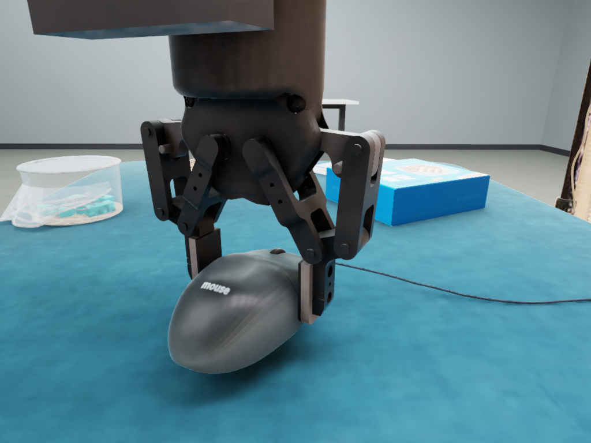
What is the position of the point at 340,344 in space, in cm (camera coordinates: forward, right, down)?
(25.1, 2.8, 7.7)

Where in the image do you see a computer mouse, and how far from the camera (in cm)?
[219, 316], 19.5 cm

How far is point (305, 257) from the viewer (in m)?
0.204

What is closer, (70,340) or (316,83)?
(316,83)

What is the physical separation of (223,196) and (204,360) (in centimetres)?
8.5

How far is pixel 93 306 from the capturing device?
0.290 meters

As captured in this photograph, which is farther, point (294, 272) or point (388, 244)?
point (388, 244)

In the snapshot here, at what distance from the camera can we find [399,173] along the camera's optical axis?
1.724 ft

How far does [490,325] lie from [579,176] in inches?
40.42

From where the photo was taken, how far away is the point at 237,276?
0.212 m

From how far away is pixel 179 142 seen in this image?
230mm

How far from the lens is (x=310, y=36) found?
174 mm

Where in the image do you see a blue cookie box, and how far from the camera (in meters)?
(400, 186), 0.456 meters

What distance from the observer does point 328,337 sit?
0.844 feet

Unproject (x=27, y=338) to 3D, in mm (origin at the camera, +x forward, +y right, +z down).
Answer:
(253, -169, 74)

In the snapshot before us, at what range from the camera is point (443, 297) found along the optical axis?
0.308 metres

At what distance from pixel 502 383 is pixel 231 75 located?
0.693 feet

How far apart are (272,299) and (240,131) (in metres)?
0.087
